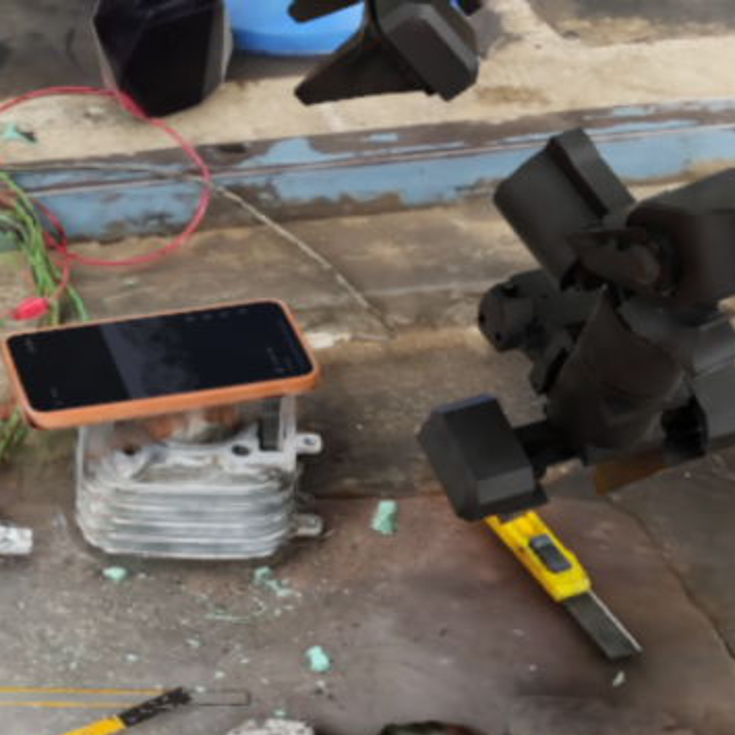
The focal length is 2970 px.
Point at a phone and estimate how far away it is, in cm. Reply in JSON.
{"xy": [268, 353], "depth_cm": 168.4}
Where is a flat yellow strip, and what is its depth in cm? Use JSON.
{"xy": [104, 727], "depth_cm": 157.9}
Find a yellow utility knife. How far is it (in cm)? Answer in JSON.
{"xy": [568, 578], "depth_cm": 168.6}
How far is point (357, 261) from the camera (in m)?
1.874
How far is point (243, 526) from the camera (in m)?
1.682
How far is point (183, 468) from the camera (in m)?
1.670
